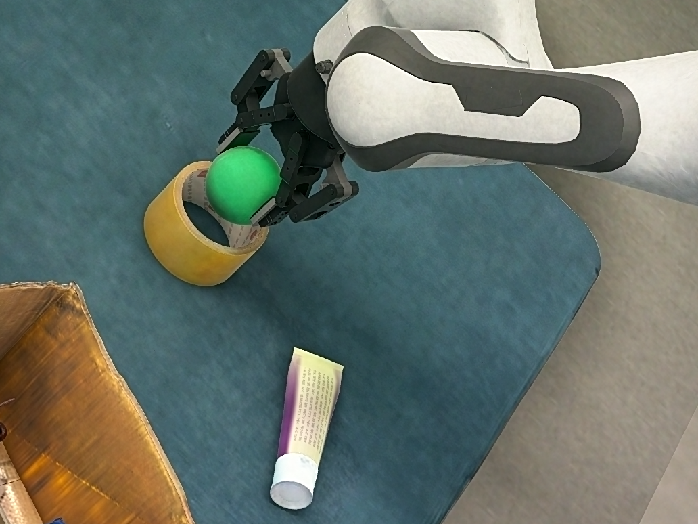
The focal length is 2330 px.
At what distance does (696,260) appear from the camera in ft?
11.661

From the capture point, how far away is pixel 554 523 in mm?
3101

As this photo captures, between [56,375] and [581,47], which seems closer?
[56,375]

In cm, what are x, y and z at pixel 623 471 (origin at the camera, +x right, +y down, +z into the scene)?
(37.9, 28.9, 322.7)

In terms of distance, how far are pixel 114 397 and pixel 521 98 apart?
360 millimetres

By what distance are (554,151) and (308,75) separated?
0.316 metres

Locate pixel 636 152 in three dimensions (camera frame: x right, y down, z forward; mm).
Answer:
(182, -69, 1482)

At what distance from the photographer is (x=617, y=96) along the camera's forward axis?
1.477 m

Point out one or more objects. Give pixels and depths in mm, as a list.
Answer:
- yellow tape (191, 246): 1898 mm
- green ball (234, 174): 1856 mm

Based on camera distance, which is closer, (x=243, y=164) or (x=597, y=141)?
(x=597, y=141)

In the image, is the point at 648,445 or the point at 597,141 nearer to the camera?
the point at 597,141

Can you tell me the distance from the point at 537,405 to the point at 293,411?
1342 mm

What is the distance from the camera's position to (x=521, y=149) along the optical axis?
59.79 inches

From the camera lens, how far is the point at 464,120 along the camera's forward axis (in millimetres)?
1543

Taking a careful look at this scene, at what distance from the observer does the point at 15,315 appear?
1.659 metres

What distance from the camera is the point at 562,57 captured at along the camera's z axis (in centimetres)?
362.8

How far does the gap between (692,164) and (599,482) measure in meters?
1.761

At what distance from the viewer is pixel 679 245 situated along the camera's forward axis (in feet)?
11.650
